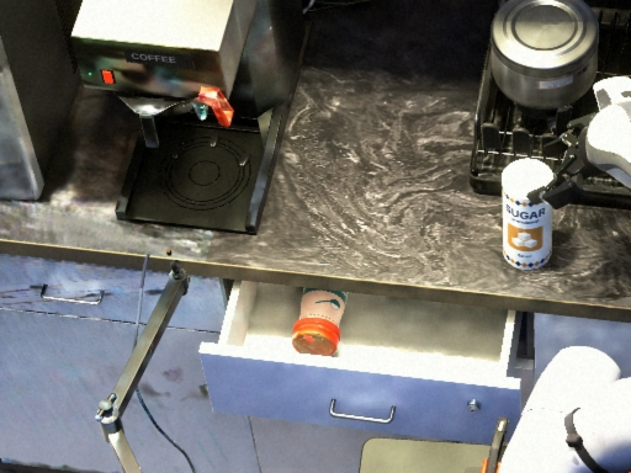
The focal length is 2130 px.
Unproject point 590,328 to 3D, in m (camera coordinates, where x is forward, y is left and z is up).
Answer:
(3.253, -0.421, -0.140)

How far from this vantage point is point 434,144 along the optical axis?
133.30 inches

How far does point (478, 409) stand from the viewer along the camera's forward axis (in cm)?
320.1

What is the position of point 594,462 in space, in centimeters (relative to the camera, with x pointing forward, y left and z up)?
(261.5, -34.3, -27.8)

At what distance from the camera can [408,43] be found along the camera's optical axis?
3517mm

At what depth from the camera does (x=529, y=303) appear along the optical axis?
320.7cm

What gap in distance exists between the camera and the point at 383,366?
3194 mm

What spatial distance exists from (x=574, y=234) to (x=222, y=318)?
587 mm

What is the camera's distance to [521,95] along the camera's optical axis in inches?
127.23

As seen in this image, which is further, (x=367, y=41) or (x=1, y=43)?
(x=367, y=41)

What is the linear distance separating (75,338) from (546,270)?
82.8 cm

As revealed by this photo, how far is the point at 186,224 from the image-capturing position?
331.8 cm

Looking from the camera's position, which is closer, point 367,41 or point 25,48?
point 25,48

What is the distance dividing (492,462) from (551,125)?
1.785 ft

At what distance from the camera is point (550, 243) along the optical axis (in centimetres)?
320.7

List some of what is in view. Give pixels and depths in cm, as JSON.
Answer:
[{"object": "coffee machine", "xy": [234, 60], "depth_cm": 305.1}]

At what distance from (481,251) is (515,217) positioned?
0.467ft
